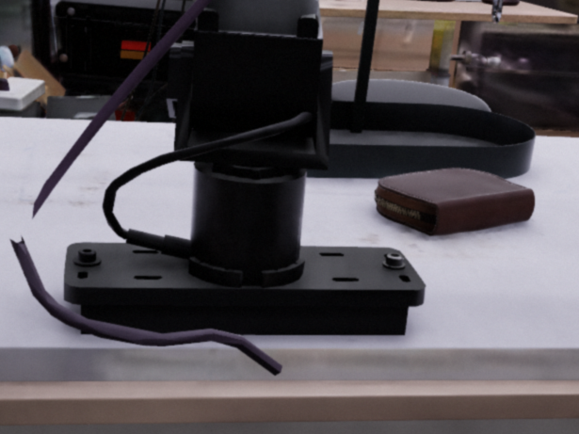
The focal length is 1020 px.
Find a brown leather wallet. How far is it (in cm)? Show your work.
Position in the image: (432, 200)
Endpoints: (376, 210), (533, 191)
Apparent size = sqrt((533 - 376)**2 + (210 - 191)**2) = 158 px
Actual size ~ 12.0 cm
Distance = focal length * actual size / apparent size = 1020 * 12.0 / 158 = 77.5 cm
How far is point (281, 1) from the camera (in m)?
0.515
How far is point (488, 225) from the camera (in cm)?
76.0
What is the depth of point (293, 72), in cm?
53.1
